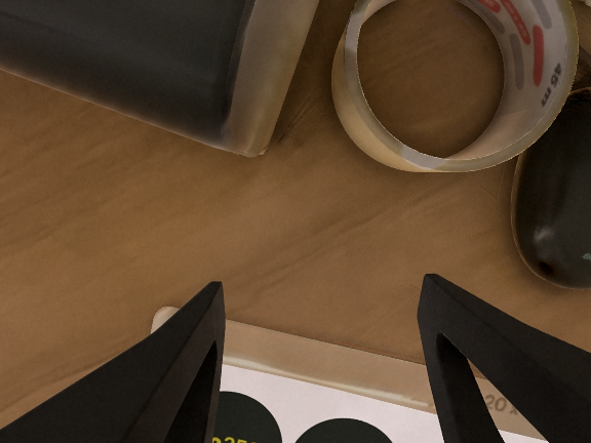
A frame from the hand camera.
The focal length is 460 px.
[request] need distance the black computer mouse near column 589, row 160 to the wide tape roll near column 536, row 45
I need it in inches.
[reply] around 2.2 inches
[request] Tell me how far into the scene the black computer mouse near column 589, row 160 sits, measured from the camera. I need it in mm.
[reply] around 202 millimetres
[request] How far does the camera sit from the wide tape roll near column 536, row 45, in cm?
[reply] around 19.6 centimetres
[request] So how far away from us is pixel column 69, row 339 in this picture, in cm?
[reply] around 23.6 centimetres
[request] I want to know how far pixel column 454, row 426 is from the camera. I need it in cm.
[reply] around 9.5 centimetres
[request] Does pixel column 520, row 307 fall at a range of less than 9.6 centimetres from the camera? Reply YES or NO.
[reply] NO
